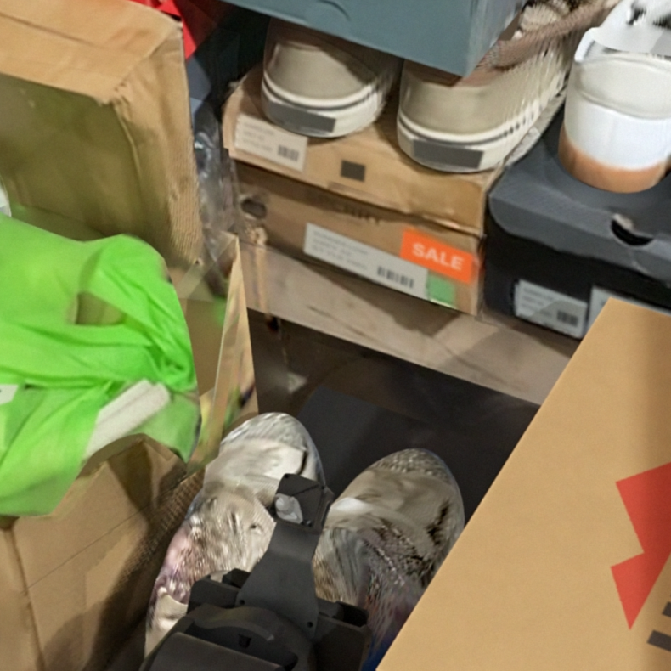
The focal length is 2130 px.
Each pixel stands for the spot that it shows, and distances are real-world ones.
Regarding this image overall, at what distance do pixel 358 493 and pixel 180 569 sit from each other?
12.2cm

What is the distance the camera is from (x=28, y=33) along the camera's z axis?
122.2cm

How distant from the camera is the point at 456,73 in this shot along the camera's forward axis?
1.22m

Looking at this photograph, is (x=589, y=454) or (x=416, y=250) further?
(x=416, y=250)

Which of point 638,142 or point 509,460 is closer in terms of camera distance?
point 509,460

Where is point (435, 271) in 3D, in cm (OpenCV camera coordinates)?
(6.3, -4.1, 135.4)

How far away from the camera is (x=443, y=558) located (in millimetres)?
1324

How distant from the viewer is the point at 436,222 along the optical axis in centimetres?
132.7

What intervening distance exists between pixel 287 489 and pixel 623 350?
0.695 feet

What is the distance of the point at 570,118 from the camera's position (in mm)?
1274

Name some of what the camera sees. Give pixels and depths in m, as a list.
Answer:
- tan shoe box [389, 257]: 1.365 m
- green bag [27, 435]: 1.134 m

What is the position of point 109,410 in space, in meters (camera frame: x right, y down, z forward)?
(-0.121, 0.040, 1.139)

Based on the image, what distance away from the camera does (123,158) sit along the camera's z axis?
1245 millimetres

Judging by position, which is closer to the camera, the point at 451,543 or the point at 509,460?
the point at 509,460

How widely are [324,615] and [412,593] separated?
0.515 ft

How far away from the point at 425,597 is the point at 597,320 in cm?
22.9

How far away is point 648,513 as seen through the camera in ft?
3.63

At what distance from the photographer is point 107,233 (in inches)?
51.39
